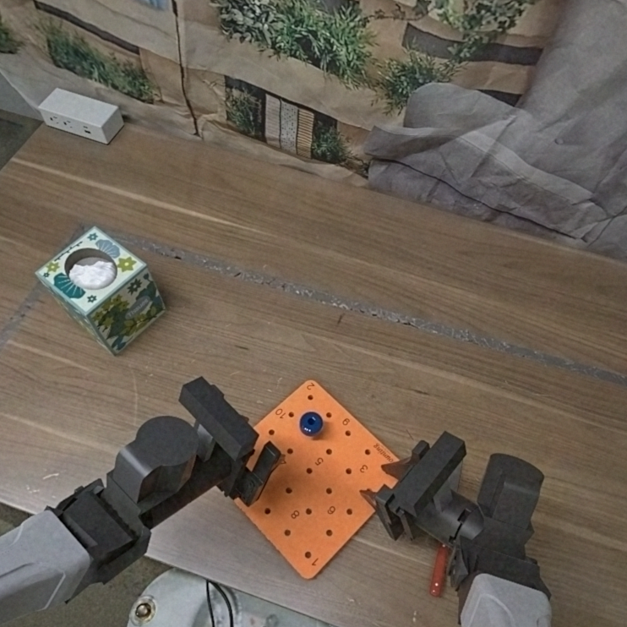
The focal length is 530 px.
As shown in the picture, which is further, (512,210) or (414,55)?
(512,210)

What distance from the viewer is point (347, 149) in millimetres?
959

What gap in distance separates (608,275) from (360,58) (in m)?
0.572

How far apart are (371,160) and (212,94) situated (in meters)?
0.303

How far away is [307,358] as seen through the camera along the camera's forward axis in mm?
851

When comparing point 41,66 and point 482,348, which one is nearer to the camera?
point 482,348

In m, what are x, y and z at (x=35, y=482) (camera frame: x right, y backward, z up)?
(-0.384, -0.743, -0.235)

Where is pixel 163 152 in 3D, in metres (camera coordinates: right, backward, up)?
(-0.294, -1.087, 0.315)

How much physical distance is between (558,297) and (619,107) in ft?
1.014

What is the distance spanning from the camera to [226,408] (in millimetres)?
537

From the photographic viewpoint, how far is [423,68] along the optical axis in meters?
0.784

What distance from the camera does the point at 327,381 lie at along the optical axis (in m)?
0.831

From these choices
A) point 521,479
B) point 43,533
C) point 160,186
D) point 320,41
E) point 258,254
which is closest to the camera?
point 43,533

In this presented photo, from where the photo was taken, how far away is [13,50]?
1.070 meters

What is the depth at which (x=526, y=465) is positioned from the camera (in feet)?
1.808

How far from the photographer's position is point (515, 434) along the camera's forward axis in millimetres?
789

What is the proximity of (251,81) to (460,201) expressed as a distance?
1.393 ft
